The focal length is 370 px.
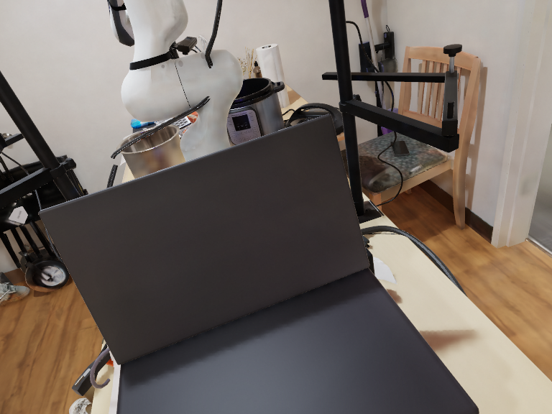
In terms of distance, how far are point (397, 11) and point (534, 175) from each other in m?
1.128

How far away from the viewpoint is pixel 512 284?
1.620 m

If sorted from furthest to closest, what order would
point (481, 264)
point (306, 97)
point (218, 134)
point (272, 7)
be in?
1. point (306, 97)
2. point (272, 7)
3. point (481, 264)
4. point (218, 134)

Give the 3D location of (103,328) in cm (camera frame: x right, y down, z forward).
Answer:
(-24.6, 17.2, 52.6)

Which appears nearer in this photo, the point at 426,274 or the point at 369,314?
the point at 369,314

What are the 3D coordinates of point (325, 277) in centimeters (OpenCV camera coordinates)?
(7.8, 11.1, 57.9)

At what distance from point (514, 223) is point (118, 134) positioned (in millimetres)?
2109

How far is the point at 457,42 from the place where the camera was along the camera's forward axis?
1.656 metres

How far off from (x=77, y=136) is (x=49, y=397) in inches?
51.73

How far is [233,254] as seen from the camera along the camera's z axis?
0.540 m

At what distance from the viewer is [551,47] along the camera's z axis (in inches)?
51.20

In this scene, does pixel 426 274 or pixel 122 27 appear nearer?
pixel 426 274

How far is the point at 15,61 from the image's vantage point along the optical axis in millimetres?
1824

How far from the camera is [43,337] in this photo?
6.447 ft

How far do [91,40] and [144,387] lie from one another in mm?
1883

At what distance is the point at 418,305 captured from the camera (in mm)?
661

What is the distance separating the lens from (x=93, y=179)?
2.210 meters

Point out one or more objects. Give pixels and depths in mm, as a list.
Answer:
- trainer (17,291): 2254 mm
